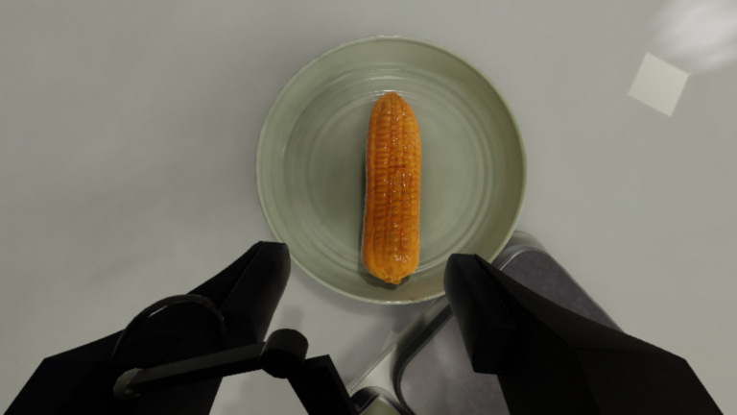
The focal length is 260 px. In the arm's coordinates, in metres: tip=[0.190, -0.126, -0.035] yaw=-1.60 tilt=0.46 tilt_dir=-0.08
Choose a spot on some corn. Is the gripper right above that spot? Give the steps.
Corn: at (391, 262)
Going straight down, the gripper lands at: (365, 254)
Offset right in the picture ≈ 0.016 m
Offset up in the picture ≈ -0.004 m
Picture right, in the arm's axes = (cos(yaw), sin(yaw)) = (cos(-1.60), sin(-1.60)) = (-0.029, -1.000)
Picture up, in the arm's axes = (-sin(yaw), cos(yaw)) = (1.000, -0.029)
Move = offset right · picture right + offset up · picture up = 0.016 · (-0.029, -1.000) + (-0.004) · (1.000, -0.029) = (-0.004, -0.016) m
New position = tip + move = (0.190, -0.126) + (-0.004, -0.016) = (0.186, -0.142) m
Distance to move = √((-0.004)² + (-0.016)²) = 0.016 m
Lined up (within 0.02 m)? 0.016 < 0.02, so yes
